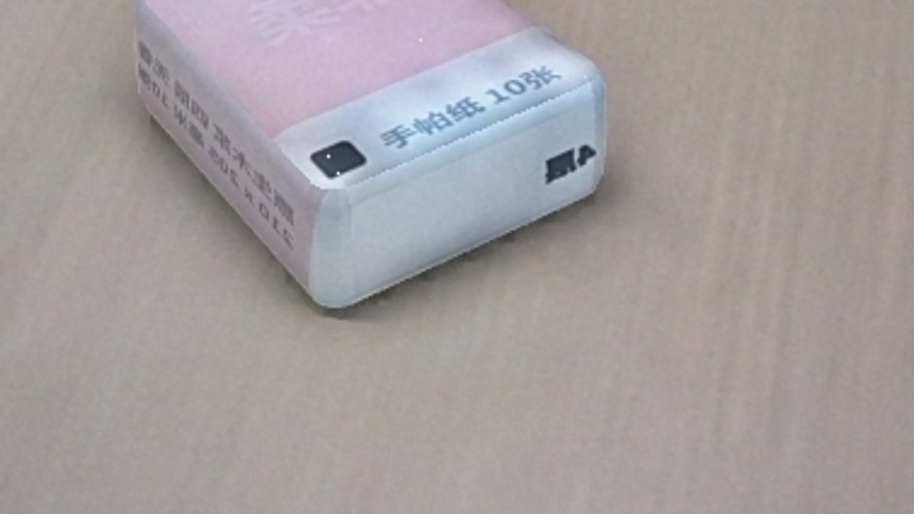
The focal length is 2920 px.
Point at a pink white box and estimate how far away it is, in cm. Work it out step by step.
Position in the image: (391, 132)
Edge pixels: (198, 167), (528, 16)
Size in pixels = sqrt((528 - 198)**2 + (167 - 16)**2) = 363 px
Actual size ~ 6.4 cm
Depth = focal length * actual size / size in pixels = 2920 * 6.4 / 363 = 51.5 cm
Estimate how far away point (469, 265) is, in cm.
50.4
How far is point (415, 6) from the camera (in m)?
0.52
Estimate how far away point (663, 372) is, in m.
0.48
